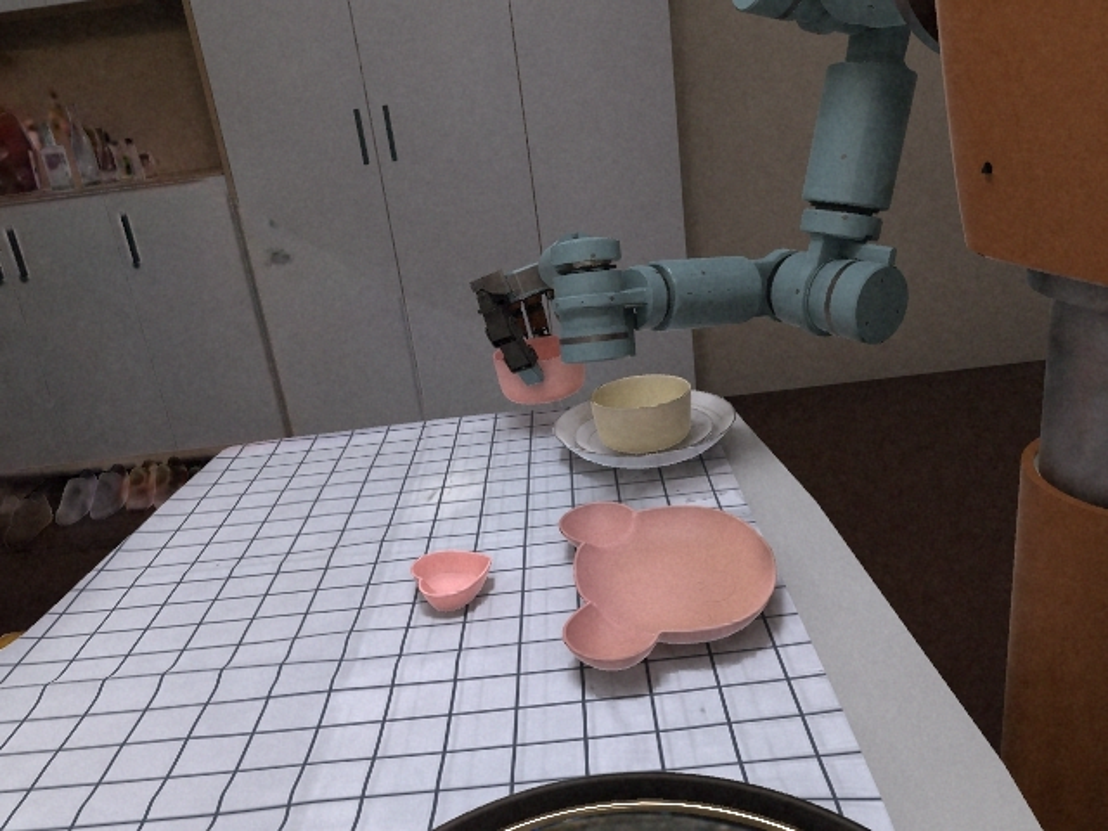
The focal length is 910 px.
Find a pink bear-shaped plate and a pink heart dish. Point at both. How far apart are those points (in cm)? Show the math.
Pink bear-shaped plate: at (682, 587), depth: about 72.8 cm
Pink heart dish: at (444, 584), depth: about 78.2 cm
Difference across the image: about 19.7 cm
Depth difference = 78.2 - 72.8 = 5.4 cm
Distance = sqrt(difference across the image^2 + depth difference^2) = sqrt(19.7^2 + 5.4^2) = 20.4 cm
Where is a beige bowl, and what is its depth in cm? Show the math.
Location: (624, 418)
Edges: (594, 419), (690, 409)
Apparent size = sqrt((690 - 594)^2 + (419 - 409)^2) = 97 px
Actual size: about 10.2 cm
Depth = focal length * actual size / apparent size = 910 * 10.2 / 97 = 95.7 cm
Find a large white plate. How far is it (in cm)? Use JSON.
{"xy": [565, 431], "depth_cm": 101.9}
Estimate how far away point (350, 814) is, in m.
0.548
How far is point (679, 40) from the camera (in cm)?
271.3
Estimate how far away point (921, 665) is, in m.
0.622
